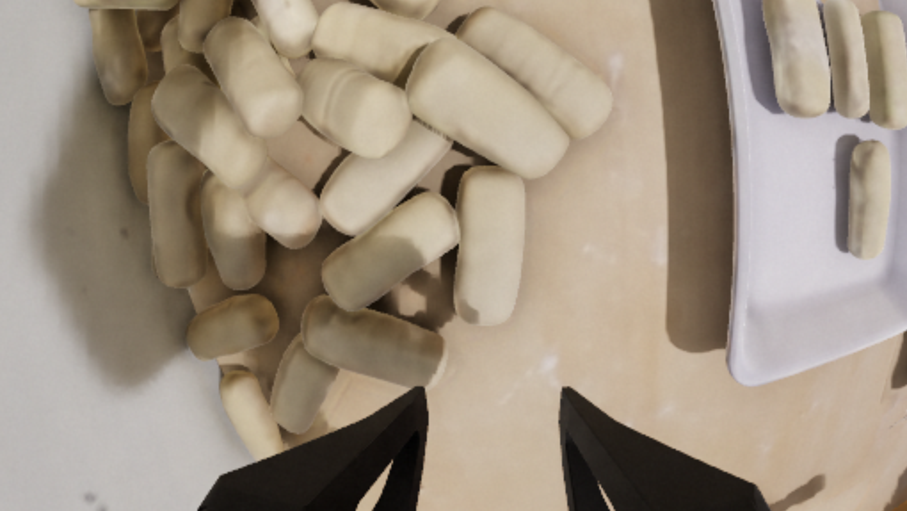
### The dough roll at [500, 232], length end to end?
I make the dough roll at [500, 232] about 2.5 in.

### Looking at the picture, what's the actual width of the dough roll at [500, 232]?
1.0 in

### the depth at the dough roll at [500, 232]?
Depth: 5.9 in.

